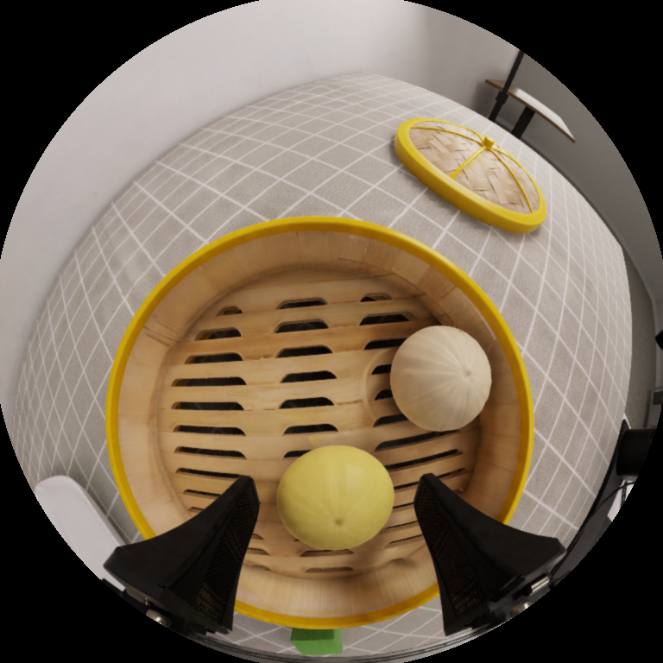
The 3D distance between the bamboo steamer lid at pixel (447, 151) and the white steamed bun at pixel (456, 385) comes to 25 centimeters.
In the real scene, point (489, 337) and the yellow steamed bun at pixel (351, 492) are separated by 9 centimeters, point to point.
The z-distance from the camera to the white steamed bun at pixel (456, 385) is 8 centimeters.
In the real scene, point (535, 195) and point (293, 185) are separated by 30 centimeters, point to point.
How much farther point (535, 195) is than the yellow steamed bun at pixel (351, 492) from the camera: 10 centimeters.
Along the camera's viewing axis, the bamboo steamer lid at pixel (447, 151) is 18 centimeters out.
